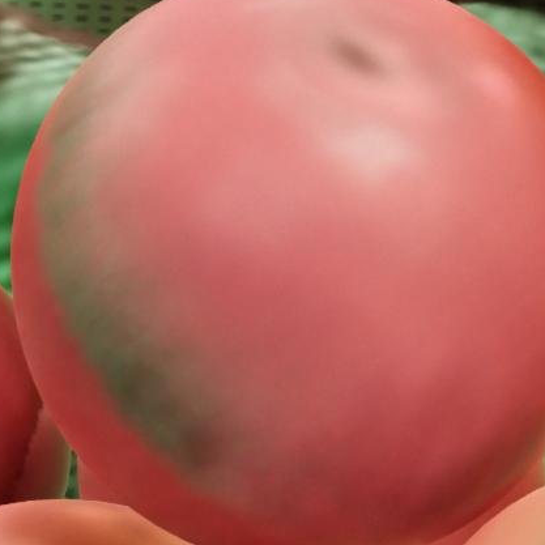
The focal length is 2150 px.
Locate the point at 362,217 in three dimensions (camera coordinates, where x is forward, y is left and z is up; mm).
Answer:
(258, -11, 7)

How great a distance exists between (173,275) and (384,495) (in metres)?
0.04

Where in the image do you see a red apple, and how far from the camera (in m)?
[245,301], 0.258 m

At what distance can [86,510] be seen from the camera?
300 millimetres

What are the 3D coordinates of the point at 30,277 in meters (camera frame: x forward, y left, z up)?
(0.277, 0.031, -0.001)

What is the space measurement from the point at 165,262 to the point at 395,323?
29mm

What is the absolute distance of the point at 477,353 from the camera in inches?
10.38

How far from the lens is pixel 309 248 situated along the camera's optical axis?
0.26 m

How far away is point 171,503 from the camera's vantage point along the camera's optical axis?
0.28 metres

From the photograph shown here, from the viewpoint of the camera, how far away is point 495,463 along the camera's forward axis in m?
0.27

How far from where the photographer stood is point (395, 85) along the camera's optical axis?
0.879 feet

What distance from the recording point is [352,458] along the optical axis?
10.40 inches

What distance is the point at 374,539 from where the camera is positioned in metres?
0.28
